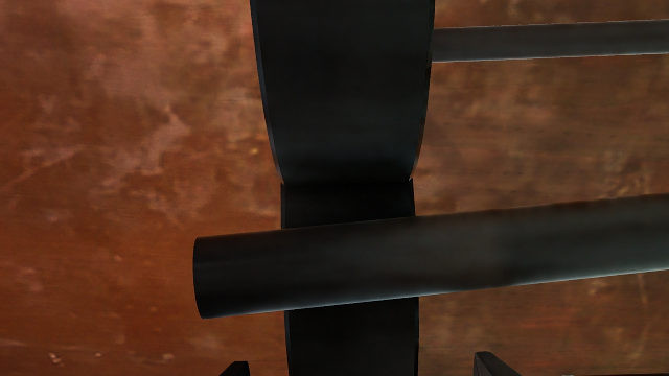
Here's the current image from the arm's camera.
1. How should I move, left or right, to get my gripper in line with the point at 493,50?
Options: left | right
right
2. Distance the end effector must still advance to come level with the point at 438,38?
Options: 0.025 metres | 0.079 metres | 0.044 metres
0.079 metres
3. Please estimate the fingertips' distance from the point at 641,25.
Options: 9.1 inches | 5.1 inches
5.1 inches
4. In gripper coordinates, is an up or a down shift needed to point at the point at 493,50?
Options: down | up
up
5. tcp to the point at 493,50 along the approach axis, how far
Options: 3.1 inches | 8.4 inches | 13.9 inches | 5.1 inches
3.1 inches
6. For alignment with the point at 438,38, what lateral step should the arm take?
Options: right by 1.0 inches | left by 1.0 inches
right by 1.0 inches
